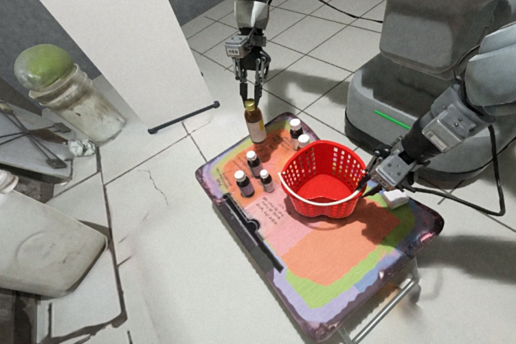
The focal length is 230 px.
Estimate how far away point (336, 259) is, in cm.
57.6
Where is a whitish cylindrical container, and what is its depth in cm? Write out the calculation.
Pixel: (93, 117)
Edges: (64, 120), (98, 89)
Size in the image = sqrt((98 - 64)^2 + (120 - 89)^2) = 46 px
Real size ≈ 28.1 cm
Distance = focal length * real size / size in the image = 230 * 28.1 / 46 = 140.5 cm
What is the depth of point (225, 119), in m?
1.395
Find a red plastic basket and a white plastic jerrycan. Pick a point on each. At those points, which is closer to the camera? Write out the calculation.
Red plastic basket: pixel (309, 198), depth ≈ 53.4 cm
White plastic jerrycan: pixel (6, 247), depth ≈ 80.2 cm
Comparison: 53.4 < 80.2
Answer: red plastic basket
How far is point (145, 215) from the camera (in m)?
1.153
